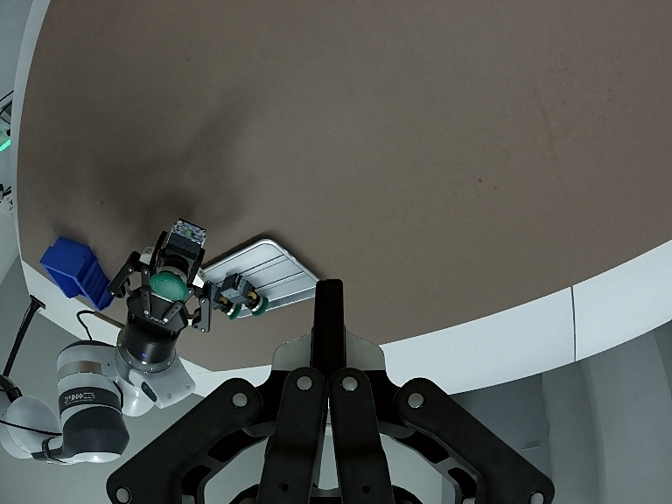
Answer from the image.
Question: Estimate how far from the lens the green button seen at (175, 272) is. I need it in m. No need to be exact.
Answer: 0.25 metres

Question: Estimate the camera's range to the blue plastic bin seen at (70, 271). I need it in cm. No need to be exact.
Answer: 41 centimetres

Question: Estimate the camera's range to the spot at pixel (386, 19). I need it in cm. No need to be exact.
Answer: 18 centimetres

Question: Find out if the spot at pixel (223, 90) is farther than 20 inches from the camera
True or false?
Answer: false

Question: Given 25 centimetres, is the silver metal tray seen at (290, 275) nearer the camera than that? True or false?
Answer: false

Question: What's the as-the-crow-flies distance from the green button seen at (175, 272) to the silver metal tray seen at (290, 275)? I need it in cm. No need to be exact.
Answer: 22 centimetres

